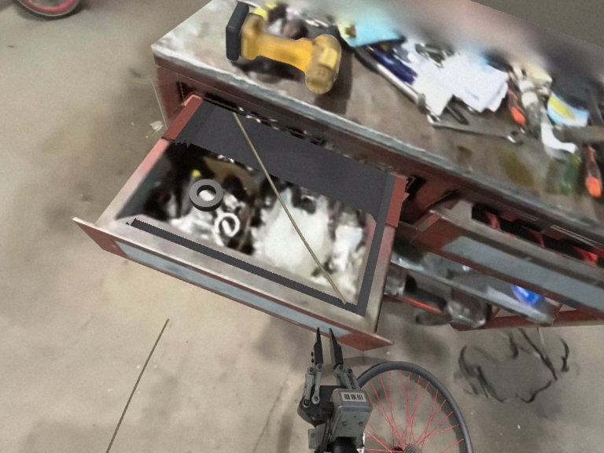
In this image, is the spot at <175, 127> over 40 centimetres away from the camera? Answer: yes
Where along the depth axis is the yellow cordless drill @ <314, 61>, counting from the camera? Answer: Approximately 50.3 centimetres.
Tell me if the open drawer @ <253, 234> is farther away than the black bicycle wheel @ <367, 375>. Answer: no
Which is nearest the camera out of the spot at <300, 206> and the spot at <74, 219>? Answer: The spot at <74, 219> is closer to the camera.
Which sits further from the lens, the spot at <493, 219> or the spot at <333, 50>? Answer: It's the spot at <493, 219>.
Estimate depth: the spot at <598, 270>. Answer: The spot at <598, 270> sits about 59.3 centimetres away.
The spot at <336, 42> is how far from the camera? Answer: 52.8 centimetres or so.
